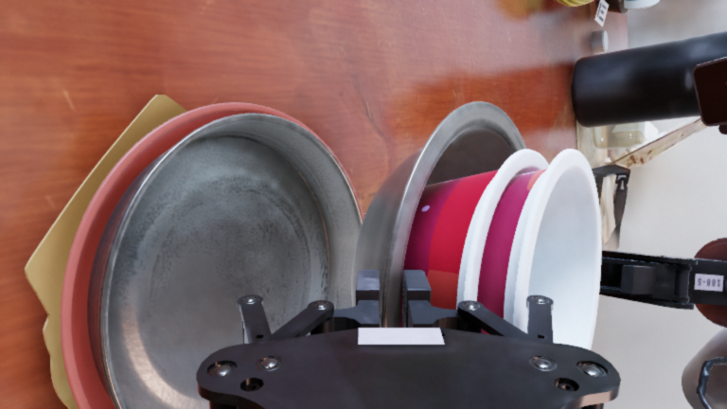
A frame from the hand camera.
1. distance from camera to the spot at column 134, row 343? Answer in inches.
7 inches
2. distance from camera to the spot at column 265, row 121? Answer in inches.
8 inches
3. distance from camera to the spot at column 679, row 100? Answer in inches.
25 inches
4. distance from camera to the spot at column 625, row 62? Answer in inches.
26 inches
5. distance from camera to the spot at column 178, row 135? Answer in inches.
8 inches
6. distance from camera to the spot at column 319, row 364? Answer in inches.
4 inches
